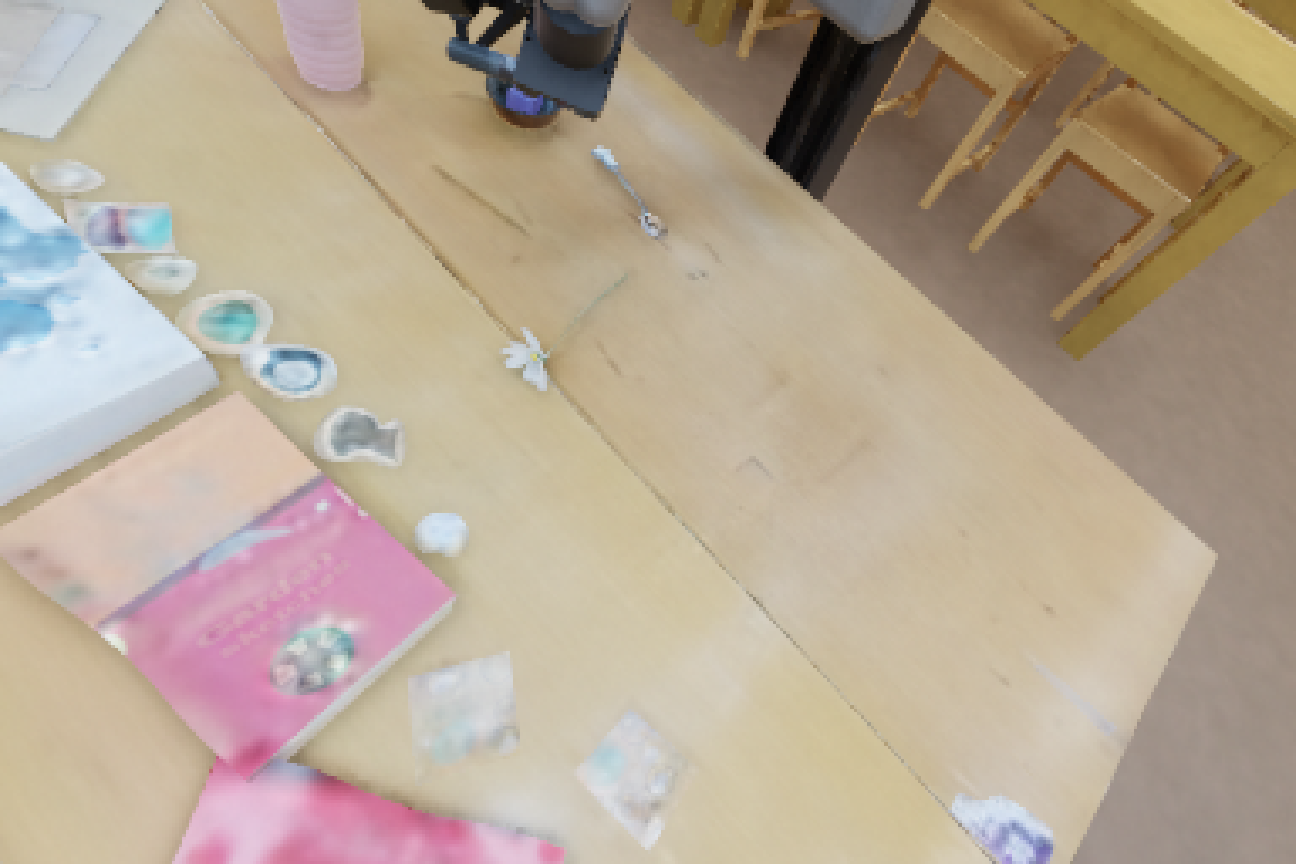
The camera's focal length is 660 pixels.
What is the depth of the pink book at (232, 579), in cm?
44.3
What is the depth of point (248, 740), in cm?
38.0
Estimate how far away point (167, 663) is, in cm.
38.9
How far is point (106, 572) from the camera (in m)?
0.403
